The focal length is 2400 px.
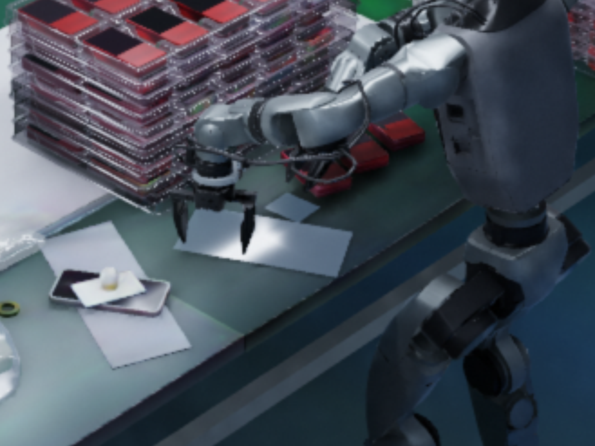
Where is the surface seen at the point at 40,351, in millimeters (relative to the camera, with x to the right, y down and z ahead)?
(-341, 170, 3184)

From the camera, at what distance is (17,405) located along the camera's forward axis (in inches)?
121.49

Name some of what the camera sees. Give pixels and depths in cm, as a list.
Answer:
- long rectangular sheet [127,336]: 321.0 cm

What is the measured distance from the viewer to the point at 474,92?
3.244m

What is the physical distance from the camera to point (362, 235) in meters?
3.427

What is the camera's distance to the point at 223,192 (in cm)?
327.3

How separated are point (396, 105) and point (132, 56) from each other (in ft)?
1.354

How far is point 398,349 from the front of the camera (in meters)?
3.489

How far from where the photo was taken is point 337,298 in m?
4.589

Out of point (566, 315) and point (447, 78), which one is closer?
point (447, 78)

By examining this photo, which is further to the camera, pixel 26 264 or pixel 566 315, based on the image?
pixel 566 315

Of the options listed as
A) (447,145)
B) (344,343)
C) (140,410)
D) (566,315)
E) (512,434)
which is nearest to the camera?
(140,410)

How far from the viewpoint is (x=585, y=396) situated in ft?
14.273

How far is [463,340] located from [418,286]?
0.898 meters

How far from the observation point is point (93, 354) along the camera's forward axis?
10.430 ft

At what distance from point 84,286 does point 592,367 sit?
1425 mm

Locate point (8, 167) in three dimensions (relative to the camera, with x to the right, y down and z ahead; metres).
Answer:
(-0.428, -0.083, 3.552)

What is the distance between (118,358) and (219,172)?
11.59 inches
